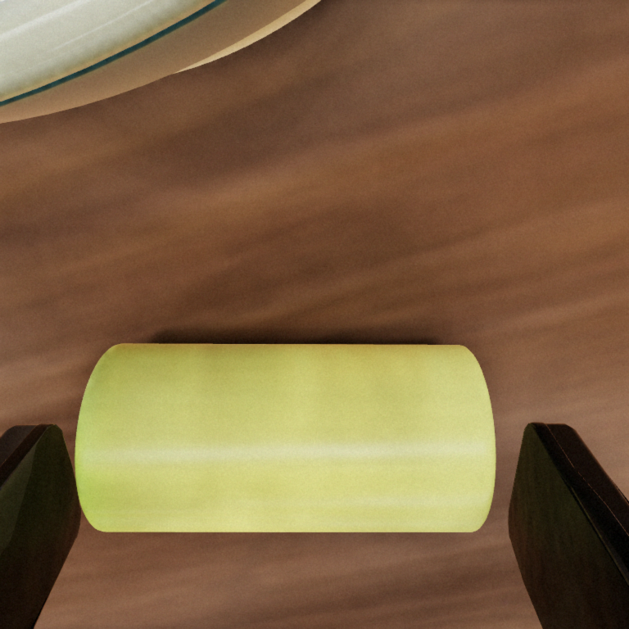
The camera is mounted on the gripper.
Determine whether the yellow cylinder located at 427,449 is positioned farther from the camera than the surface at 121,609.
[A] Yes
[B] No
[B]

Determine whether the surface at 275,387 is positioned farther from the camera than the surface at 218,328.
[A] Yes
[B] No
[B]

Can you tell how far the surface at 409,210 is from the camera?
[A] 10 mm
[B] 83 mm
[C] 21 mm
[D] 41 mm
[B]

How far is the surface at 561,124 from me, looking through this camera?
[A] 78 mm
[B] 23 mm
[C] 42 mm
[A]

